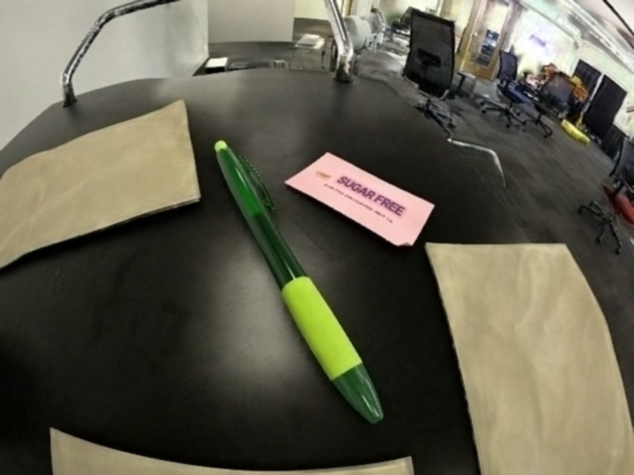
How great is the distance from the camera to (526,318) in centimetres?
9.1

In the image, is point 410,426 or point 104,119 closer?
point 410,426

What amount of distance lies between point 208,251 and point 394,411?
84mm

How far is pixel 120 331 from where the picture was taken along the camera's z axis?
0.247 ft

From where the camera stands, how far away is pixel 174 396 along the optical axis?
0.217 feet

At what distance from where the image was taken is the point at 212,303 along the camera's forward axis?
0.087 metres

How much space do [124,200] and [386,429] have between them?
0.452 feet

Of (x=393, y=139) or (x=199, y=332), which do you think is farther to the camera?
(x=393, y=139)

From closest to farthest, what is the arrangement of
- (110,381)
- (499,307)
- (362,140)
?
1. (110,381)
2. (499,307)
3. (362,140)

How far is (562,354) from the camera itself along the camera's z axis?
0.080m

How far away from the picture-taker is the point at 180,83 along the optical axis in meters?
0.207

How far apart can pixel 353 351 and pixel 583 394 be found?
110 mm

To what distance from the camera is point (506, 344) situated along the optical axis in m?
0.083

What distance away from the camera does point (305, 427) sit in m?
0.066

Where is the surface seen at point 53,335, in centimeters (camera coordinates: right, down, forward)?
(-9.7, 3.6, 6.7)

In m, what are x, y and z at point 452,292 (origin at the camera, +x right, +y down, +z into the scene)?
(0.051, 0.021, 0.096)

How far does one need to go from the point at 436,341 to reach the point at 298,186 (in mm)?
85
